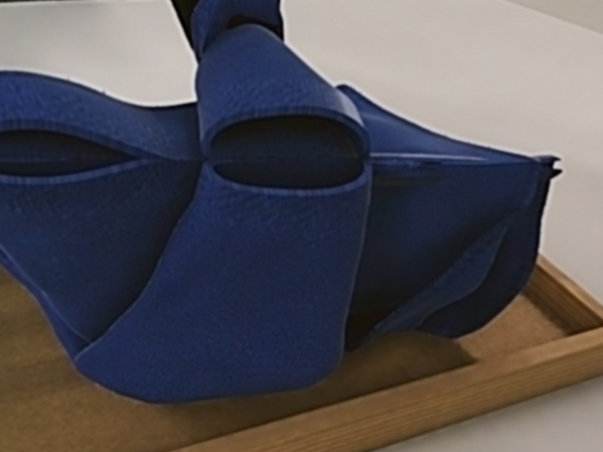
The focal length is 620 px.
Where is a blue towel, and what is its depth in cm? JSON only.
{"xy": [250, 260], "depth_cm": 16.5}
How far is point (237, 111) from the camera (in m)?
0.151
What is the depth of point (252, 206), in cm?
15.2
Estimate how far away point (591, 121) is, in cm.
55.1
